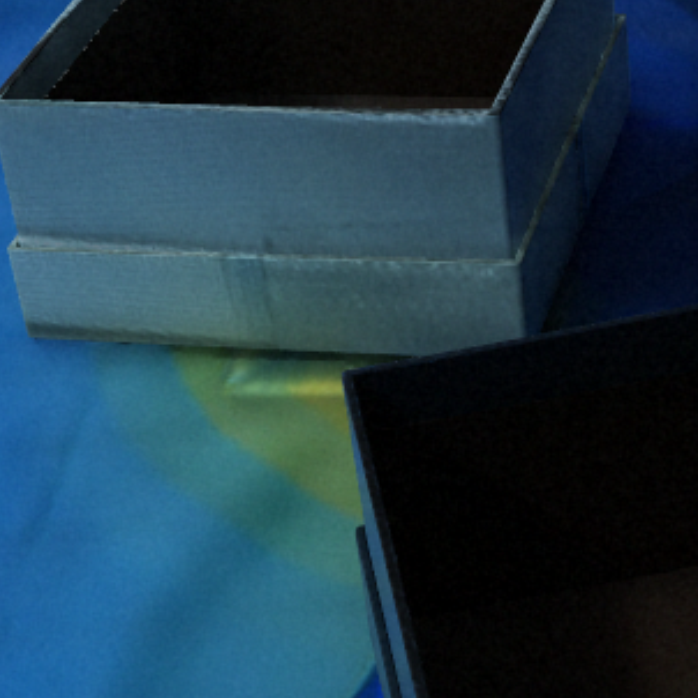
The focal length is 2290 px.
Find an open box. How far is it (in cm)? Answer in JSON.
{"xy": [269, 68], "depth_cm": 76.7}
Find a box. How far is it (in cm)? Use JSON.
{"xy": [179, 306], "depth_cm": 64.8}
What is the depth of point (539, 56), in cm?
61.8
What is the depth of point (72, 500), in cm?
60.7
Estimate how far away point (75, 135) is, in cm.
63.3
